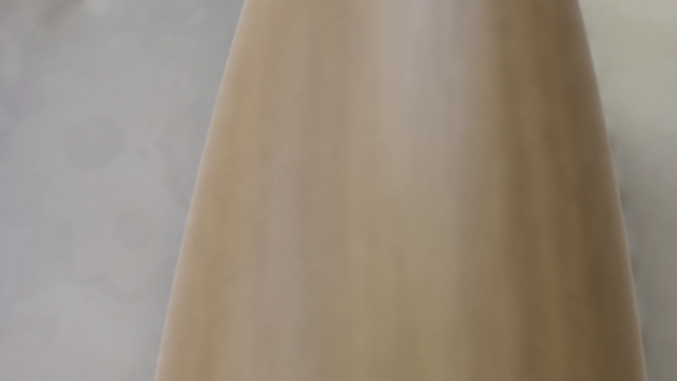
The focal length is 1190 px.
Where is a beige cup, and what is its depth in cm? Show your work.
Position in the image: (363, 121)
Edge pixels: (175, 275), (632, 275)
Span in pixels = 632 - 175 = 457 px
Real span ≈ 6.0 cm
Depth = focal length * real span / span in pixels = 1190 * 6.0 / 457 = 15.6 cm
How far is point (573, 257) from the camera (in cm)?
14.7
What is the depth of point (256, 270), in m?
0.14
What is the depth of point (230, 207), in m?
0.15
